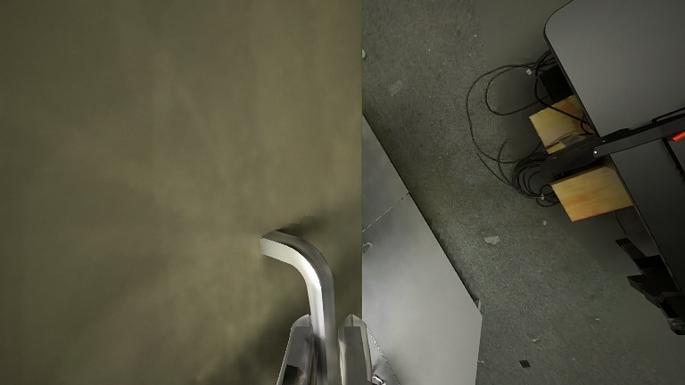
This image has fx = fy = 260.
Taking the spot at (302, 3) as the reference, how far behind it is the spot at (441, 284) in depth?
861 mm

distance from the spot at (302, 3) to the spot at (402, 277)?
804 mm

Using depth, how far is the spot at (441, 284) from the spot at (465, 339)?
189 mm

In three-dimensional space, how far apart are the spot at (142, 317) and the spot at (344, 39)?
153 mm

So how far away from us is the spot at (142, 317) in this picture?
75 mm

Find the distance between the spot at (465, 339) and the camera.
917 mm

Which of the spot at (344, 39) and the spot at (26, 319) is at the greater distance from the camera?
The spot at (344, 39)

